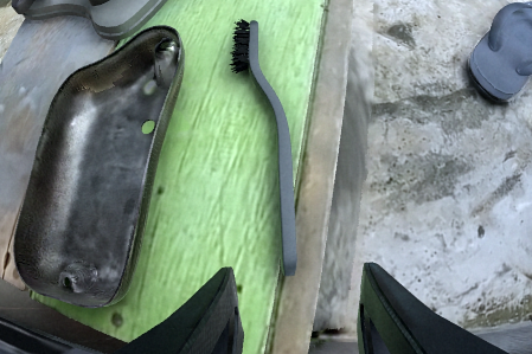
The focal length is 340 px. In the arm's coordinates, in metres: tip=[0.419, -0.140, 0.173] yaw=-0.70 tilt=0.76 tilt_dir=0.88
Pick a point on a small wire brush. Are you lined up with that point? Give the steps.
Small wire brush: at (283, 174)
Going straight down, the gripper lands at: (298, 280)
Gap right in the picture ~ -0.006 m
Gap up in the picture ~ 0.057 m
Picture right, in the arm's axes = (cos(yaw), sin(yaw)) = (cos(-0.70), sin(-0.70)) = (0.765, -0.644)
Picture up, in the arm's axes = (-sin(yaw), cos(yaw)) = (0.644, 0.765)
Move = gap right * picture right + gap up * picture up = -0.006 * (0.765, -0.644) + 0.057 * (0.644, 0.765) = (0.032, 0.047) m
New position = tip + move = (0.419, -0.140) + (0.032, 0.047) = (0.451, -0.093) m
Distance to move = sqrt(0.032**2 + 0.047**2) = 0.057 m
Lined up (within 0.02 m)? 0.057 >= 0.02, so no
